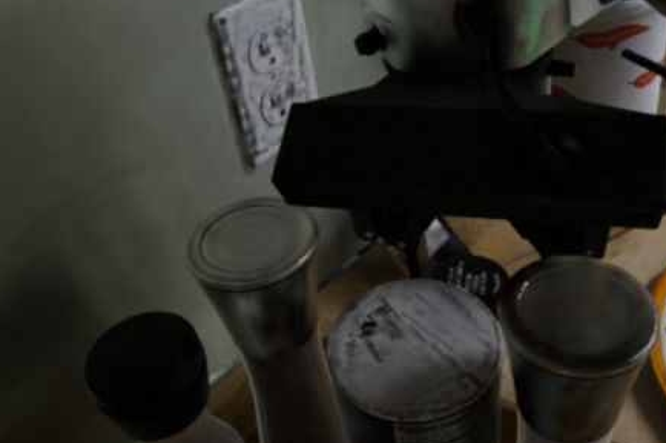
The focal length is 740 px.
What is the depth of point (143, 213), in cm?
44.2
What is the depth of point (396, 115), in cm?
27.2
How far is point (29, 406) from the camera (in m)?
0.430
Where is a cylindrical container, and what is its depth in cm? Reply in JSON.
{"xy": [398, 417], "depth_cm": 32.6}
